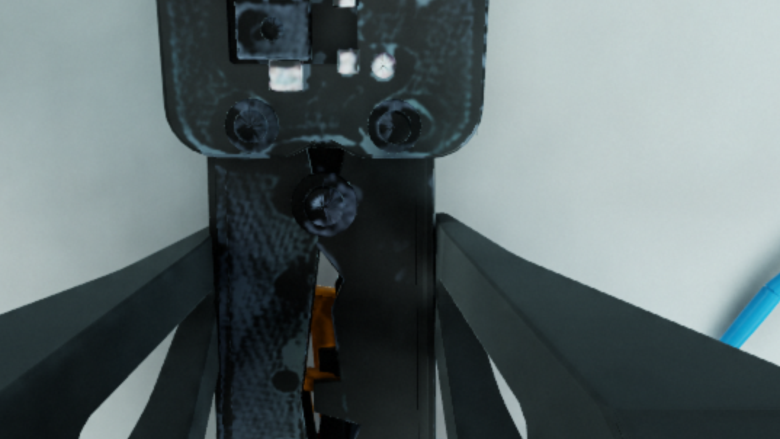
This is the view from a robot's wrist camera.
**Question:** Give the lateral move that would center the gripper on the blue network cable at (x=737, y=335).
(A) 10.5 cm to the left
(B) 10.5 cm to the right
**Answer:** B

**Question:** How far from the camera would you say the blue network cable at (x=737, y=335) is?
(A) 24.7 cm
(B) 9.6 cm
(C) 39.6 cm
(D) 15.4 cm
**Answer:** D

**Question:** to point at the surface at (x=773, y=337) how must the gripper move in left right and up down
(A) 11.9 cm to the right, 4.6 cm up
(B) 11.9 cm to the left, 4.6 cm up
(C) 11.9 cm to the left, 4.6 cm down
(D) 11.9 cm to the right, 4.6 cm down
**Answer:** D

**Question:** In the image seen by the wrist camera, must the arm shift upward or downward to aim at the blue network cable at (x=737, y=335)?
(A) up
(B) down
**Answer:** B

**Question:** How far in front of the end effector tip, along its axis, is the surface at (x=773, y=337)?
(A) 2.2 cm
(B) 1.1 cm
**Answer:** A

